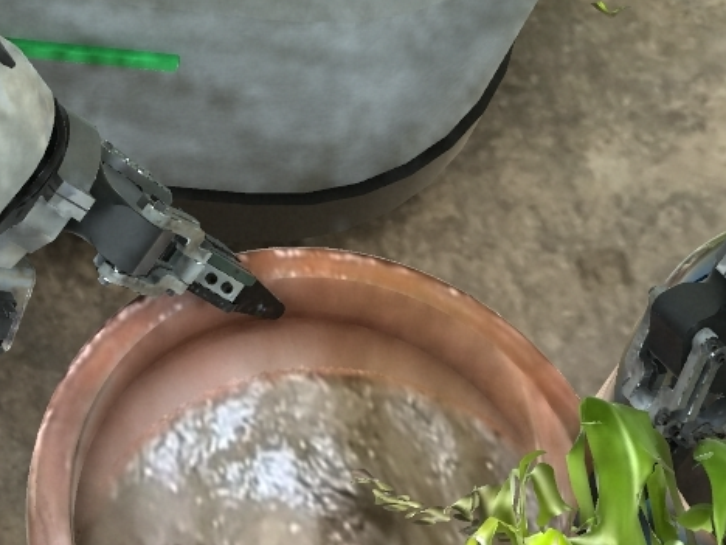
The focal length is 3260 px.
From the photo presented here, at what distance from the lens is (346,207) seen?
165.9cm

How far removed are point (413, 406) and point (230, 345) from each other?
0.088 m

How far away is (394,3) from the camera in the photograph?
1523 millimetres

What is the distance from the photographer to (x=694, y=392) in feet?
4.617

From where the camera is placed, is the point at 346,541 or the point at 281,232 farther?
the point at 281,232

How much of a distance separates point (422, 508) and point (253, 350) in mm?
129

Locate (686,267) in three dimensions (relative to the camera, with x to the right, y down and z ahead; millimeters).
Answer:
(153, -2, 1537)

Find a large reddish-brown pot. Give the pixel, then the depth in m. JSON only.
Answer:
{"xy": [213, 496], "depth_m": 1.431}

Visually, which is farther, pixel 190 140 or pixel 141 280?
pixel 190 140

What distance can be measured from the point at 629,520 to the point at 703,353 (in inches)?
6.16

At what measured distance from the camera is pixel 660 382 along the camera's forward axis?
4.686 feet

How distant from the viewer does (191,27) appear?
1.502m

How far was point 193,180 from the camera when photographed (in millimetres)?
1615

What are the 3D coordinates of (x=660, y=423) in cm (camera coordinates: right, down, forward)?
(12.9, 6.5, 141.3)

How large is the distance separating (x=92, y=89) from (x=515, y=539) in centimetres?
35.5

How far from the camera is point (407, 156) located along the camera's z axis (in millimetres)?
1652

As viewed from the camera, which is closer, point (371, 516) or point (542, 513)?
point (542, 513)

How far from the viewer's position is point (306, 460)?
145.0 cm
